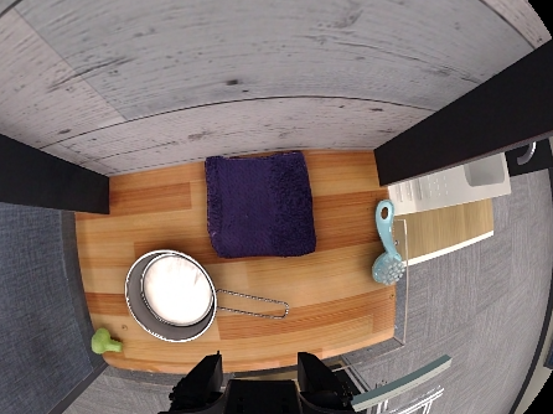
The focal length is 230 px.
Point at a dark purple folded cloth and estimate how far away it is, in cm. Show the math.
Location: (241, 215)
Opposite edges: (207, 209), (312, 203)
Size in pixels = √((312 - 207)² + (209 - 203)²) = 105 px
Physical size ≈ 10.9 cm
Depth = focal length · physical size / size in pixels = 230 · 10.9 / 105 = 23.9 cm
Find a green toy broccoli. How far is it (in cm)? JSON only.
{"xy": [99, 343], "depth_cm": 19.5}
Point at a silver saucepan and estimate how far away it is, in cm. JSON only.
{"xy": [156, 296], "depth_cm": 22.9}
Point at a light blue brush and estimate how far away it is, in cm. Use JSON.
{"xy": [387, 270], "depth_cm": 21.9}
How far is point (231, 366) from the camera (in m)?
0.228
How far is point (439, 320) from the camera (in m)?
0.855
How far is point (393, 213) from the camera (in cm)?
25.0
